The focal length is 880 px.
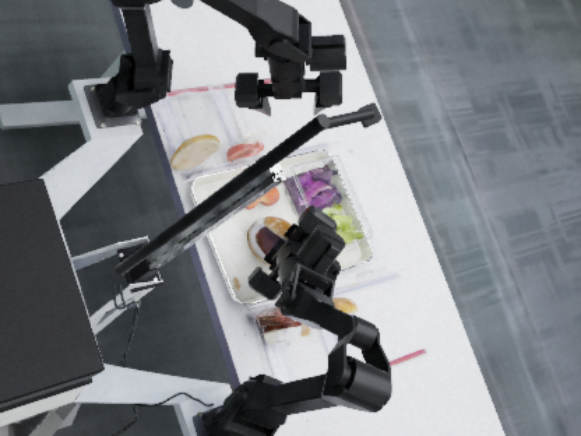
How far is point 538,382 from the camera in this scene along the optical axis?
3126 mm

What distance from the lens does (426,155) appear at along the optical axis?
3219 mm

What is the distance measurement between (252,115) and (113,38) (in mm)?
979

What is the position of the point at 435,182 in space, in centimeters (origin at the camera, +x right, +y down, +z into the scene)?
(52.9, -13.0, 319.3)

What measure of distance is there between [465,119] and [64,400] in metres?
2.379

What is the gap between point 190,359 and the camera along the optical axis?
93.82 inches

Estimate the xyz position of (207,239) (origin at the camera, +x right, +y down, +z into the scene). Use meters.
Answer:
(-0.153, 0.040, 1.632)

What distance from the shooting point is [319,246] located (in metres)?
1.419

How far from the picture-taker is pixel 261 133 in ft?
5.898

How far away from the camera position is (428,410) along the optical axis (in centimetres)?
178.7

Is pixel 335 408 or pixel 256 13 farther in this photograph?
pixel 335 408

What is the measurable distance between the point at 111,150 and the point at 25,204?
0.914 ft

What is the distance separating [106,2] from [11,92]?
463mm

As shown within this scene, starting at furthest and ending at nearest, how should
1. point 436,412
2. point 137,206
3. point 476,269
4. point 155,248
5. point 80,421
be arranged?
point 476,269 → point 137,206 → point 80,421 → point 436,412 → point 155,248

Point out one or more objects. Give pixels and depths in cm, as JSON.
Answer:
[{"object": "bun", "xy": [189, 155], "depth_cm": 161.5}, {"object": "clear plastic box", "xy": [356, 208], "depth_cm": 181.2}, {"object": "clear plastic holder", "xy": [219, 91], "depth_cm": 176.7}]

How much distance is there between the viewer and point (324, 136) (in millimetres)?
1896

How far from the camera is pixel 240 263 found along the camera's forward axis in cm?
165.2

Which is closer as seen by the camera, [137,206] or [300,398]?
[300,398]
